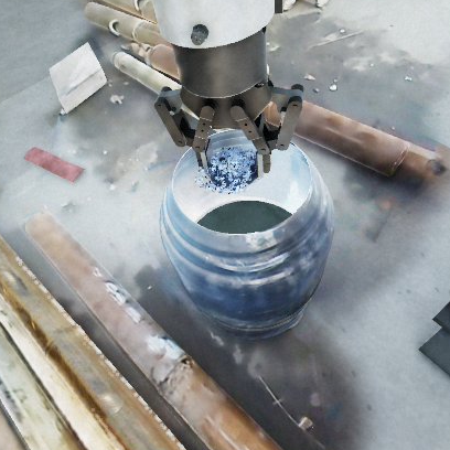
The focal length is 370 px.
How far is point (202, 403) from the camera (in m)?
0.562
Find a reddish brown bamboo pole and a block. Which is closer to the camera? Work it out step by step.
Reddish brown bamboo pole: pixel (183, 394), depth ≈ 57.7 cm
Block: pixel (77, 70), depth ≈ 119.3 cm
Comparison: 57.7 < 119.3
Closer to the camera: reddish brown bamboo pole
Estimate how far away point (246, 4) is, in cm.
23.6
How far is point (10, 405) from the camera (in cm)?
62.5
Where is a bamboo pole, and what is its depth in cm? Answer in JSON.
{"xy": [32, 417], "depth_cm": 60.6}
